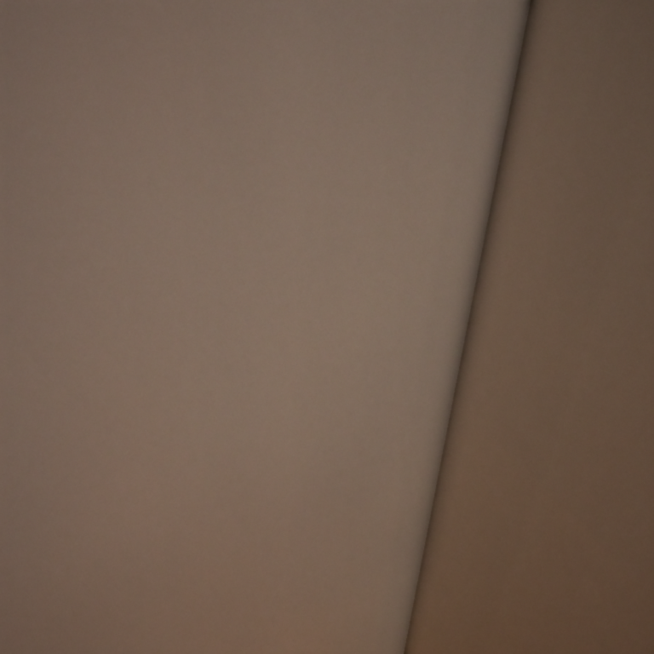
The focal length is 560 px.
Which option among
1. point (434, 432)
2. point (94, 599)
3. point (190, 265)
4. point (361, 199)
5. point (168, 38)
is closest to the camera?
point (168, 38)

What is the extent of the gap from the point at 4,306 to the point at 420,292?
264 mm

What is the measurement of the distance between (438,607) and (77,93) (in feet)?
1.80

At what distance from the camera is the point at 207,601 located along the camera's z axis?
0.47 metres

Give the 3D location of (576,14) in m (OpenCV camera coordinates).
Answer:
(0.138, -0.173, 0.309)

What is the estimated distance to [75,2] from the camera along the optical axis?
0.24 meters

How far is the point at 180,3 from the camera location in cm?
26.0

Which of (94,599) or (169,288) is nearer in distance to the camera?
(169,288)

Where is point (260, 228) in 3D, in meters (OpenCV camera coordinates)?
(-0.040, -0.058, 0.330)

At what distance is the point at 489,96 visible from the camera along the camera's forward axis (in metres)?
0.35

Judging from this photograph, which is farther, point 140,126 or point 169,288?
point 169,288

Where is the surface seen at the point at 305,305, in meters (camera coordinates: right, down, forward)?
(-0.014, -0.014, 0.370)

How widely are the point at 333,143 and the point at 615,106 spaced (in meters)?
0.15

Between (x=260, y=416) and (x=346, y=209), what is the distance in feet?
0.52

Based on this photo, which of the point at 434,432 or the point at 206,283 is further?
the point at 434,432

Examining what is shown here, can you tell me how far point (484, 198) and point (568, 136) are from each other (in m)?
0.07

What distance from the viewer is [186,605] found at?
1.506ft

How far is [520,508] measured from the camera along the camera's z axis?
1.387 ft

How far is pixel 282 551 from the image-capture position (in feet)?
1.57

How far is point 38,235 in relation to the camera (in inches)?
11.07

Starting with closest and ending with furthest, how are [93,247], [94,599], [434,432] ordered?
[93,247] < [94,599] < [434,432]

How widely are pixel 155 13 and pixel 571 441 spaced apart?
343 mm

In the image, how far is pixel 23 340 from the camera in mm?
302
